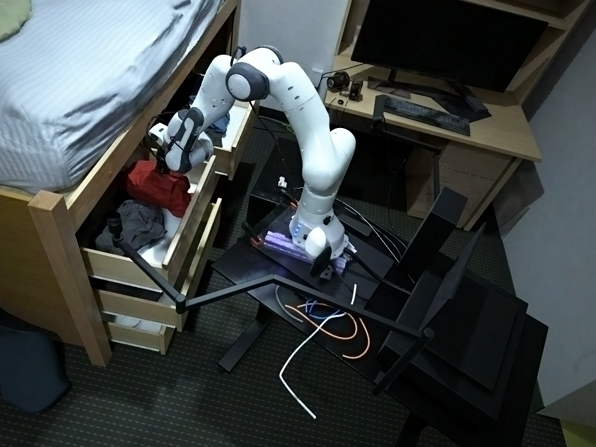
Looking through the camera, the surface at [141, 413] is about 1.74 m away.
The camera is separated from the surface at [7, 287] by 1.46 m.
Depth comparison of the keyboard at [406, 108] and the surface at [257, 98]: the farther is the keyboard at [406, 108].
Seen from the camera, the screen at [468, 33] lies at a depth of 2.20 m.
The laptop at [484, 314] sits 1.35 m from the camera.
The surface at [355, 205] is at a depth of 2.86 m.
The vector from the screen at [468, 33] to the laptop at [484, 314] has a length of 1.58 m.
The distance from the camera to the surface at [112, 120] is 1.36 m.
